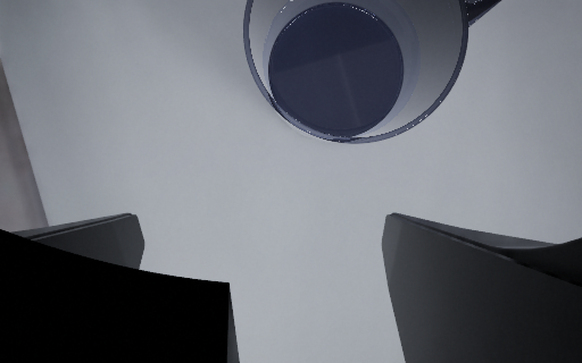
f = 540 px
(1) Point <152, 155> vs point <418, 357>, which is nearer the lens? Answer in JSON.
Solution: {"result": "point <418, 357>"}
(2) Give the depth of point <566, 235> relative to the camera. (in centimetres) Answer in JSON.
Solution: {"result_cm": 27.6}
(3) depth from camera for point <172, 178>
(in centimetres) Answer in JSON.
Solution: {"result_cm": 27.7}
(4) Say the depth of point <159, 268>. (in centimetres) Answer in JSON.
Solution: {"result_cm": 27.9}
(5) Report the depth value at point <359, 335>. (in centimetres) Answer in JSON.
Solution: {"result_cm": 28.0}
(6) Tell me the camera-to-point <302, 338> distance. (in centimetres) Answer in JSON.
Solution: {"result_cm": 28.1}
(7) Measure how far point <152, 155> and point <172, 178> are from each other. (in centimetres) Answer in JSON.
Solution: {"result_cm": 1.5}
